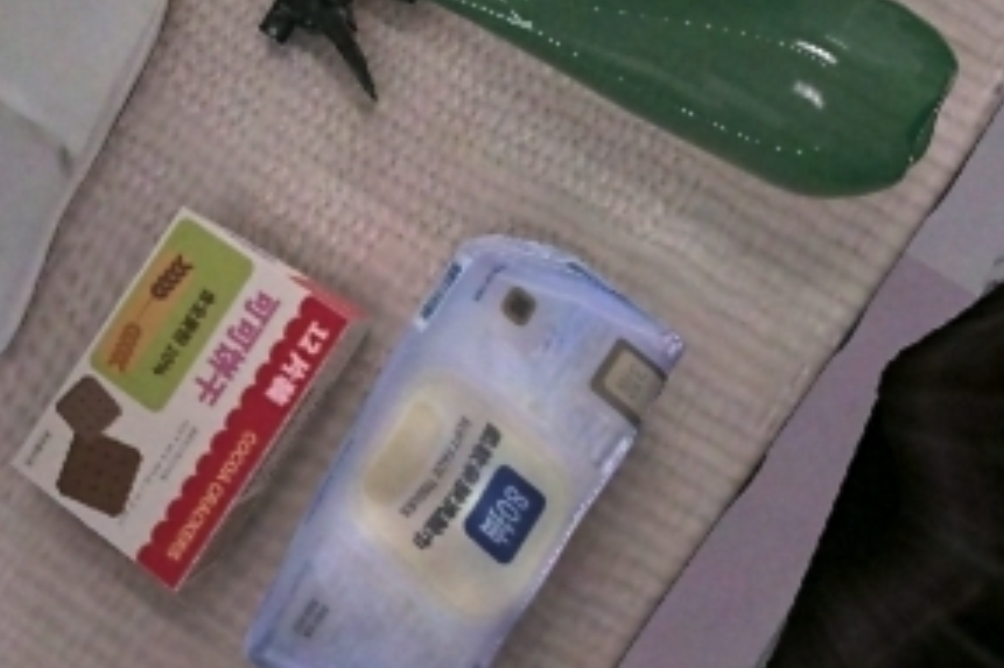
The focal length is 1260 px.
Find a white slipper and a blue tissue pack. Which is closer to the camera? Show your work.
White slipper: pixel (54, 1), depth ~ 62.8 cm
Blue tissue pack: pixel (543, 344), depth ~ 51.1 cm
Comparison: 51.1 < 62.8
Closer: blue tissue pack
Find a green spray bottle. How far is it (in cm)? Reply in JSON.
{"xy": [827, 61], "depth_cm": 51.1}
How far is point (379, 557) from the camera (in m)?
0.51
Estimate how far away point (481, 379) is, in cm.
51.2
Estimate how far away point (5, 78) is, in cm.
62.6
